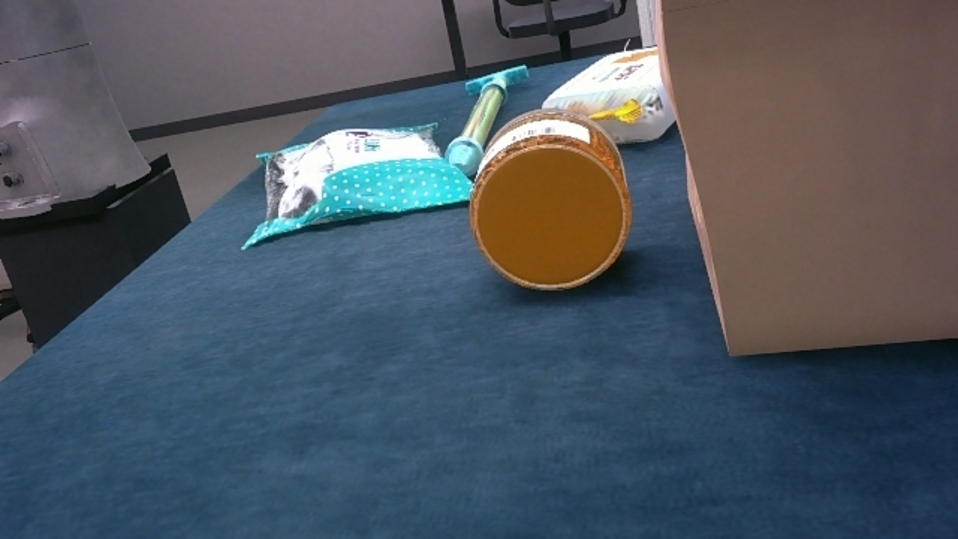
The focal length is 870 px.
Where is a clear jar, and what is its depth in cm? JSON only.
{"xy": [530, 196], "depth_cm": 42.3}
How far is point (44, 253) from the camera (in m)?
0.878
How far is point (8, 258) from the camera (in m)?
0.883
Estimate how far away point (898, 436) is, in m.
0.281
